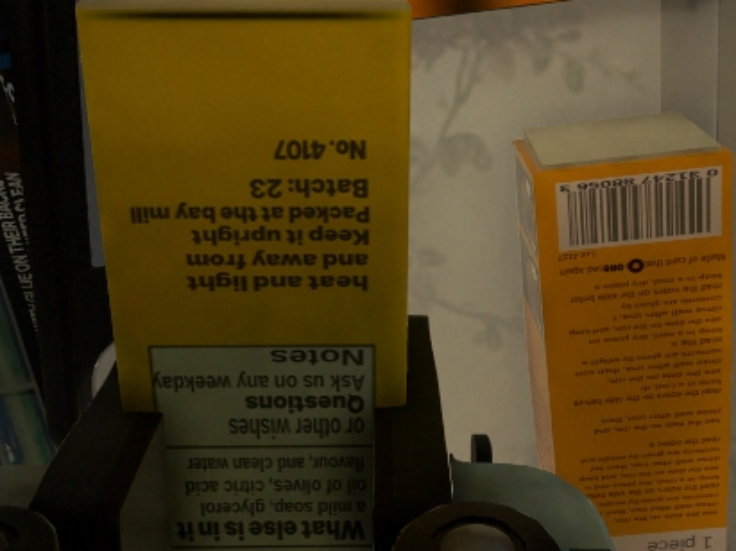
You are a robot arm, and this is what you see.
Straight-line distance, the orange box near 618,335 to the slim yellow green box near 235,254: 7 in.
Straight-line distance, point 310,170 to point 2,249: 8 in.
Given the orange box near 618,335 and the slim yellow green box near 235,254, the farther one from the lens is the orange box.
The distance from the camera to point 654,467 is 9 in.
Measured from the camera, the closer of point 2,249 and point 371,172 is point 371,172.
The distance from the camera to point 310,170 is 3 in.
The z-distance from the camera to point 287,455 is 3 in.
